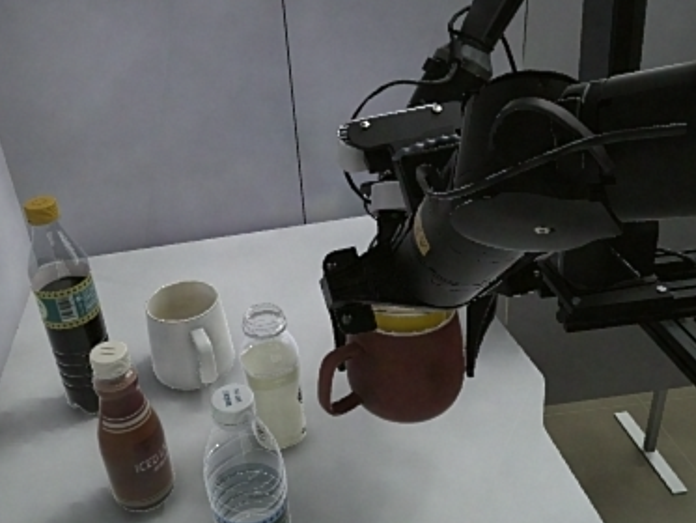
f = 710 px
The white mug at pixel (x=200, y=331) has a depth from the camera of 73 cm.
The depth at the brown coffee bottle at pixel (x=120, y=398) is 57 cm.
In this image, the depth of the red mug at pixel (x=428, y=381) is roughly 54 cm.
The estimated depth of the cola bottle at pixel (x=53, y=256) from the camera is 65 cm.
The camera sees pixel (x=116, y=254) at a depth of 104 cm.
Between pixel (x=426, y=127) and pixel (x=146, y=137), the object deeper in the scene is pixel (x=146, y=137).
